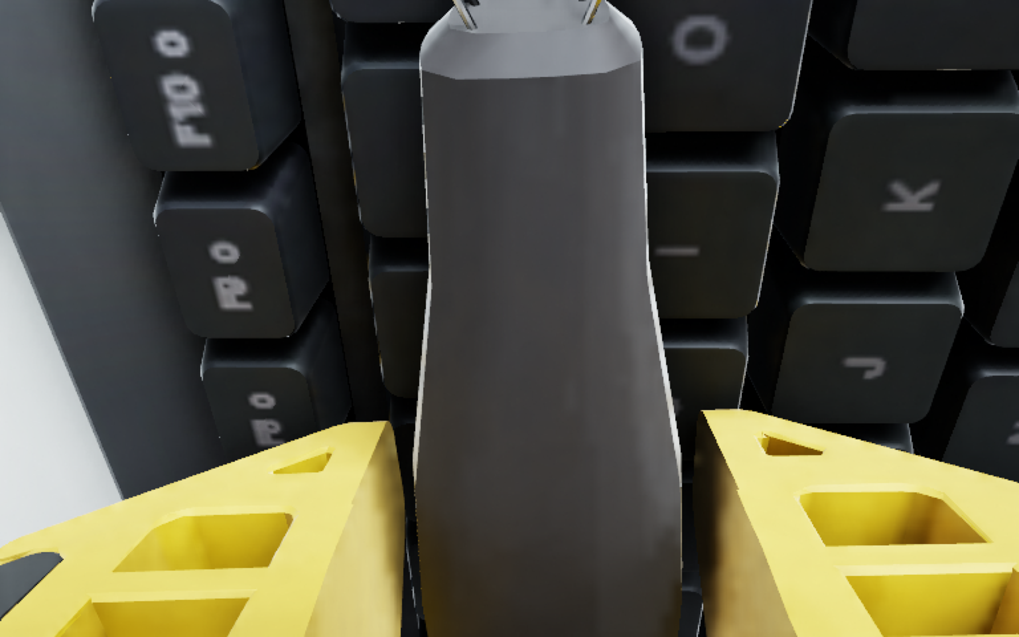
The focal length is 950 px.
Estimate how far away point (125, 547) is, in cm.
6.8
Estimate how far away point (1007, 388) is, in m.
0.094
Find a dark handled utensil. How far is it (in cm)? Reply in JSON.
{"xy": [552, 157], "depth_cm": 5.9}
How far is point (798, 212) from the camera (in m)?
0.084
